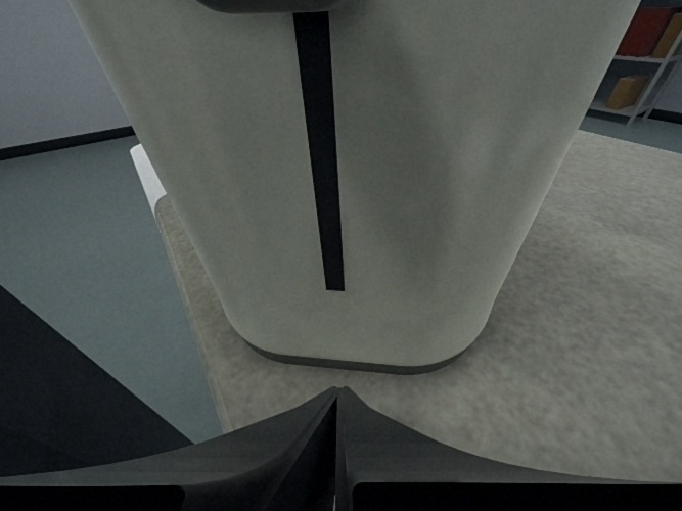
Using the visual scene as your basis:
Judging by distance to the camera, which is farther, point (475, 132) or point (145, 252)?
point (145, 252)

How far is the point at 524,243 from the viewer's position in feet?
0.666

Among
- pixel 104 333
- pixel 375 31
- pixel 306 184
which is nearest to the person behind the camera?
pixel 375 31

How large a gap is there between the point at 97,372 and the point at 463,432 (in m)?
0.476

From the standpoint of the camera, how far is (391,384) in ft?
0.427

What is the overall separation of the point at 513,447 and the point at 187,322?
1267 millimetres

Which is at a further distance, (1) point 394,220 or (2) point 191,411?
(2) point 191,411

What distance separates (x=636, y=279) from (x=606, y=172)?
171 mm

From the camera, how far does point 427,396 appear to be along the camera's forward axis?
0.411 ft

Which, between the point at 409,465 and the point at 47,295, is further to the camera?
the point at 47,295

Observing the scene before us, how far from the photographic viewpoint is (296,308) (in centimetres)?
10.9

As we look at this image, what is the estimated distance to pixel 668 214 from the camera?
222 millimetres

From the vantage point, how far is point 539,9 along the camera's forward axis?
0.048 meters

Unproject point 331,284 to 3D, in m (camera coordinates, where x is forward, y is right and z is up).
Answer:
(0.096, -0.003, -0.010)

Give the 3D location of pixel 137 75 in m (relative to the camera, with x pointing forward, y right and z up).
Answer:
(0.065, -0.044, 0.039)

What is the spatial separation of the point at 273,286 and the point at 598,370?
155mm

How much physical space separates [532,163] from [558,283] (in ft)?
0.466

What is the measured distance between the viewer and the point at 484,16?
4.8 centimetres

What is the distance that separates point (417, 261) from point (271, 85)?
0.058 m

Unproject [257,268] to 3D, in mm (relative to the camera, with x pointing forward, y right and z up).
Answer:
(97, -28, -5)

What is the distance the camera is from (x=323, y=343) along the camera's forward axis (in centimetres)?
12.2

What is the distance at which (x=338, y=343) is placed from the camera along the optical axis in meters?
0.121

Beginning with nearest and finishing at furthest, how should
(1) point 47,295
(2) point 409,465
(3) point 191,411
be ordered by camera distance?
(2) point 409,465 → (3) point 191,411 → (1) point 47,295
